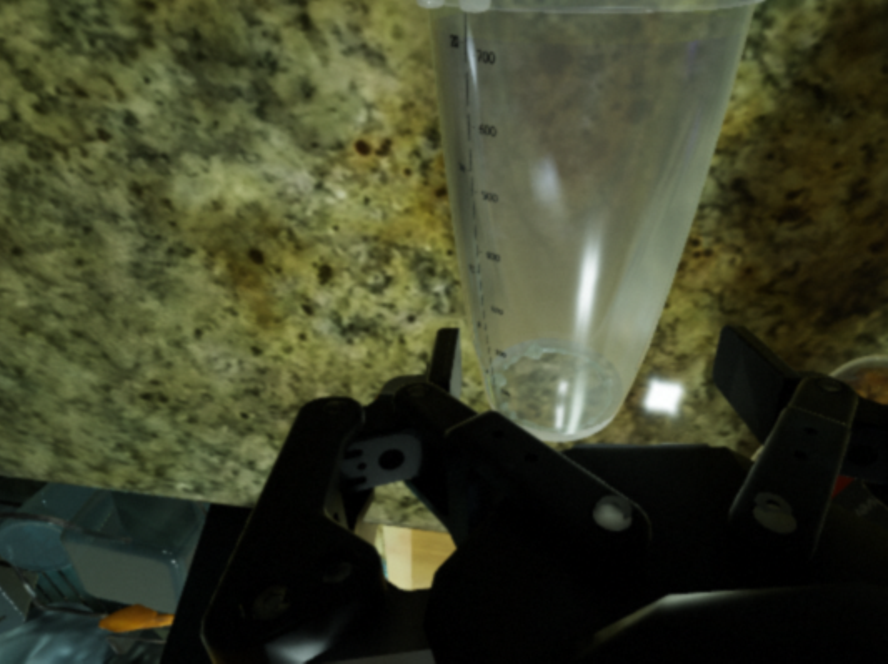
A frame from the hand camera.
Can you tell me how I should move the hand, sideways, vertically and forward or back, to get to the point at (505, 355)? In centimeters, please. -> Left by 2.8 centimeters, then down by 1.0 centimeters, then forward by 0.5 centimeters
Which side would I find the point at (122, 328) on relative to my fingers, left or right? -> Left
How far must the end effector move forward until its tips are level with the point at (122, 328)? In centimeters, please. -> 11.1 centimeters
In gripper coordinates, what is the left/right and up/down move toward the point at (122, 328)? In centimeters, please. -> Left by 25.8 centimeters, then down by 4.5 centimeters
